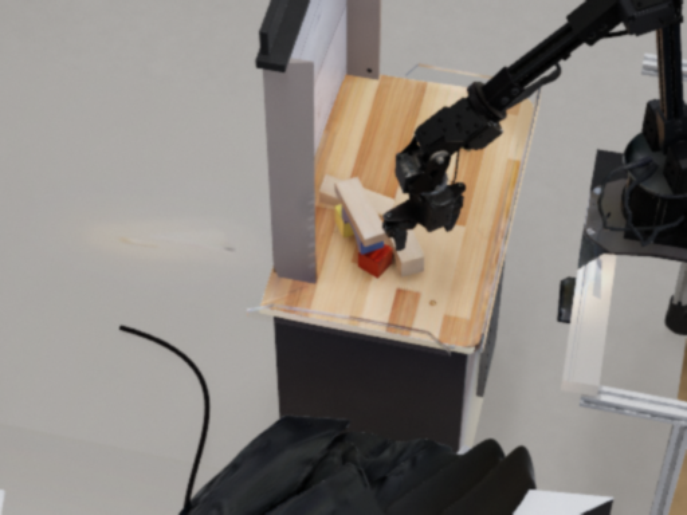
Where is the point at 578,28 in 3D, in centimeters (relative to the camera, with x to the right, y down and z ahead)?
(23.3, -22.7, 178.3)

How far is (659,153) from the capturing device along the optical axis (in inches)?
79.30

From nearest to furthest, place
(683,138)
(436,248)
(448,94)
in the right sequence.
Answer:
(683,138), (436,248), (448,94)

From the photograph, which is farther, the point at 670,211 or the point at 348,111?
the point at 348,111

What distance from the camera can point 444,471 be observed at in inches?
75.68

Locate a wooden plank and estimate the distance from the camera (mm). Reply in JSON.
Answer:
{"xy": [352, 195], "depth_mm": 2075}

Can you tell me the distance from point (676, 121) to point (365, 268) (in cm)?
40.3

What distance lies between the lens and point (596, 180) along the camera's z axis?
212.4 centimetres

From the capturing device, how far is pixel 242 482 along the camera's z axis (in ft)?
6.285

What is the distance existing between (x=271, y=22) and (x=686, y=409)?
24.63 inches

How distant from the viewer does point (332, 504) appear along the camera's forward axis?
188.8 centimetres

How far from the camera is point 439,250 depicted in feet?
6.953

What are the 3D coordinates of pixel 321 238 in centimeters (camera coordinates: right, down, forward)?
(-2.6, -2.3, 213.1)

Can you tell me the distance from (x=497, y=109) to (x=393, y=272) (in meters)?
0.321

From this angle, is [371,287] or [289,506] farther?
[371,287]

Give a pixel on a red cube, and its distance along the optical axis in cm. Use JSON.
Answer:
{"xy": [381, 260], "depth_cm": 207.5}

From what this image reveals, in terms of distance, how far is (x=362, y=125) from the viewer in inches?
88.25

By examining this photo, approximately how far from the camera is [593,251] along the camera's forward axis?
2.057 m

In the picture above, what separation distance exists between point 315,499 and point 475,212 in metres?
0.446
